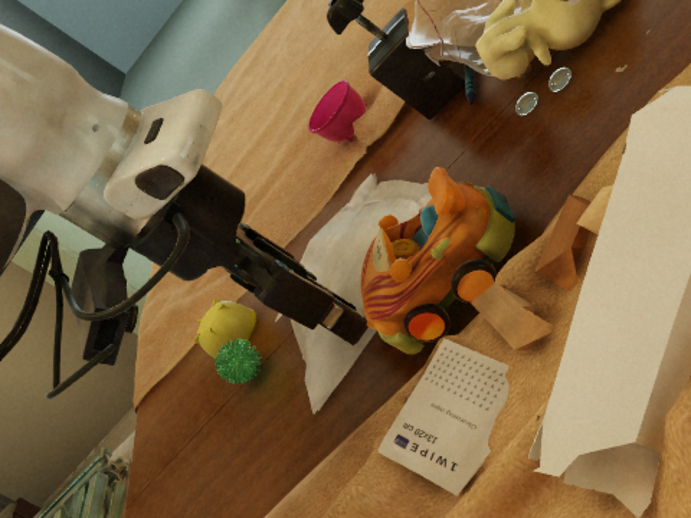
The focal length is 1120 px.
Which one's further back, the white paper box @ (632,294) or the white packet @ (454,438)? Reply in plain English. I think the white packet.
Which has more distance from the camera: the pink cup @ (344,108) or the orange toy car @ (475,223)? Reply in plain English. The pink cup, it's more distant.
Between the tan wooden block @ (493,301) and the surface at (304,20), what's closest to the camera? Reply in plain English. Looks like the tan wooden block @ (493,301).
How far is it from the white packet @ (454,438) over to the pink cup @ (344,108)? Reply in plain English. About 484 millimetres, straight-line.
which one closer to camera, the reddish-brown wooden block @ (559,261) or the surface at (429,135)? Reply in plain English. The reddish-brown wooden block @ (559,261), by the look of it.
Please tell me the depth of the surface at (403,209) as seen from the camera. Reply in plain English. Approximately 893 millimetres.
